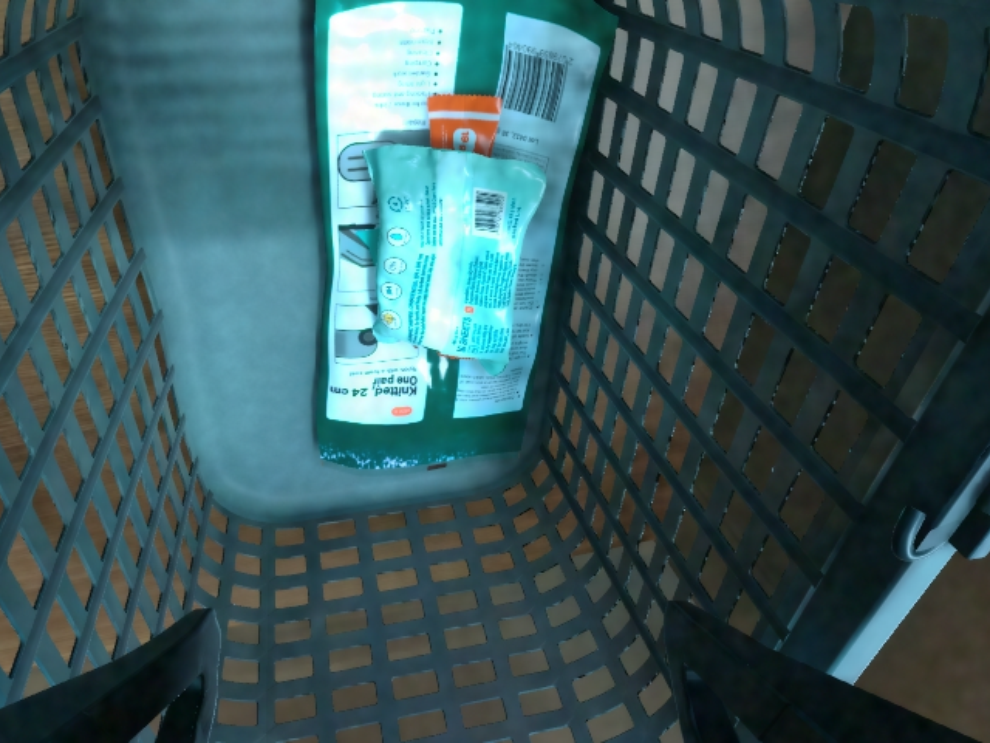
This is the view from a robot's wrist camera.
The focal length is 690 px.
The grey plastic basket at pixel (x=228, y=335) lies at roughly 397 millimetres from the camera.
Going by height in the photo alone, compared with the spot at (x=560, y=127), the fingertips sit lower.
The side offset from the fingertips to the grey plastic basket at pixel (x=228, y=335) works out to 124 millimetres to the left.
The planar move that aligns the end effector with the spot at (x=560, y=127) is 57 millimetres to the right and 126 millimetres up.
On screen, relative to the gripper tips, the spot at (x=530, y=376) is higher.
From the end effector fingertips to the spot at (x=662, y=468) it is 200 millimetres.
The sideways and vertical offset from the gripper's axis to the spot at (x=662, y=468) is 104 millimetres to the right and 31 millimetres down.
